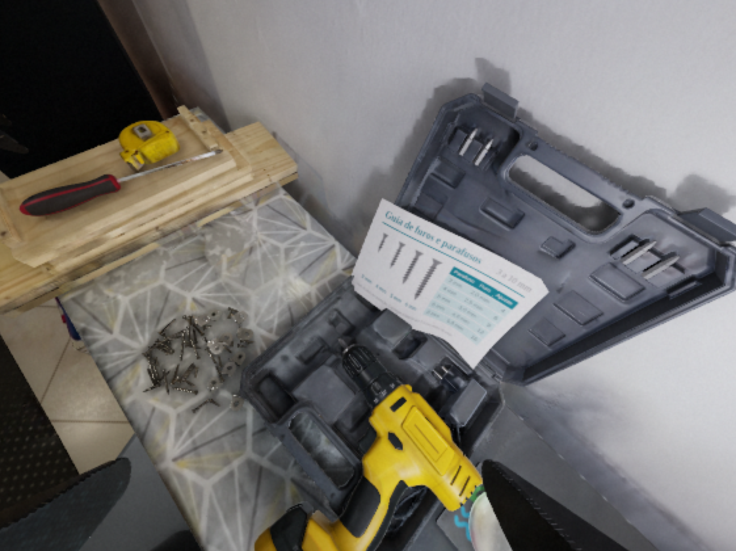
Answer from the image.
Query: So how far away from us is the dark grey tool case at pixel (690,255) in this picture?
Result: 22.9 cm
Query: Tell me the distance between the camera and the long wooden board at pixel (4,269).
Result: 35.5 cm
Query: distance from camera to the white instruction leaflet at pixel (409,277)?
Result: 36.5 cm
